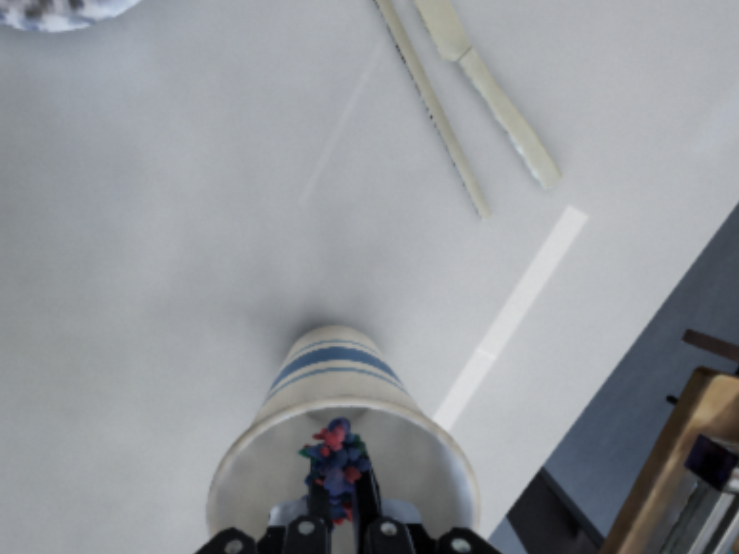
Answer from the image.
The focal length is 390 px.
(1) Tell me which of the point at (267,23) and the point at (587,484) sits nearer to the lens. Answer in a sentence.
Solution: Of the two, the point at (267,23) and the point at (587,484), the one nearest the camera is the point at (267,23).
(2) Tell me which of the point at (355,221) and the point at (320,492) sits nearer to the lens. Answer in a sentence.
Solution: Of the two, the point at (355,221) and the point at (320,492), the one nearest the camera is the point at (320,492).
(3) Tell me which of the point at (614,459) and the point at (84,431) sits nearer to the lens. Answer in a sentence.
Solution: Of the two, the point at (614,459) and the point at (84,431), the one nearest the camera is the point at (84,431).
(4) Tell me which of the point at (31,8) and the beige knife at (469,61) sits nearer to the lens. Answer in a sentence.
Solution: Of the two, the point at (31,8) and the beige knife at (469,61), the one nearest the camera is the point at (31,8).
